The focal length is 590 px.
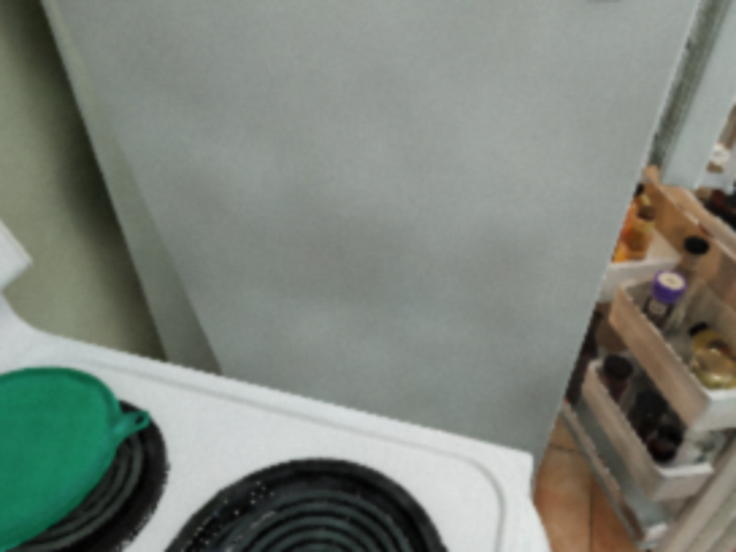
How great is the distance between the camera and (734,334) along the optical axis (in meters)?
0.99

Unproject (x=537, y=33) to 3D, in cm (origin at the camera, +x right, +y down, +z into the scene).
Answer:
(16.4, -22.8, 53.2)

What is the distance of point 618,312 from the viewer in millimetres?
1063

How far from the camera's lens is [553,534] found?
55.13 inches

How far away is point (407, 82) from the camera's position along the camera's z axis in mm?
608

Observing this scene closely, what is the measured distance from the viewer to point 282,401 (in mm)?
639

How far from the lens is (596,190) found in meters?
0.61

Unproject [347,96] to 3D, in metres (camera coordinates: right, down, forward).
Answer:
(-0.012, -0.196, 0.642)

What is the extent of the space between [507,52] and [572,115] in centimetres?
9.0

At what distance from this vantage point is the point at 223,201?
0.81 metres

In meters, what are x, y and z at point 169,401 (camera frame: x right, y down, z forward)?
(-0.196, 0.129, 0.650)

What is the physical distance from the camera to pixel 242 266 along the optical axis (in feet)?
2.88

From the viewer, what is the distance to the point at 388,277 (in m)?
0.80
